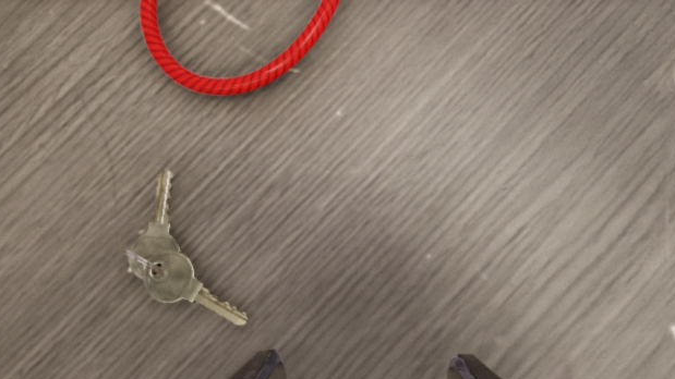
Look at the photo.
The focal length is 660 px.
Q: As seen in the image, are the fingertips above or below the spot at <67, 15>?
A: below
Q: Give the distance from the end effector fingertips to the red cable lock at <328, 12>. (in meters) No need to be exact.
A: 0.11 metres
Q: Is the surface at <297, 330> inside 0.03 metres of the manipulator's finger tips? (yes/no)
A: no
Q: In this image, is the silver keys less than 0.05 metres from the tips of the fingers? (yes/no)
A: no
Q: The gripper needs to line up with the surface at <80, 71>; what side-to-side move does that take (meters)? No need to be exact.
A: 0.09 metres left
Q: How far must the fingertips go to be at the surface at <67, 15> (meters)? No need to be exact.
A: 0.15 metres
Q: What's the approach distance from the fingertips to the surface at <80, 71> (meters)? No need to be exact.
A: 0.10 metres
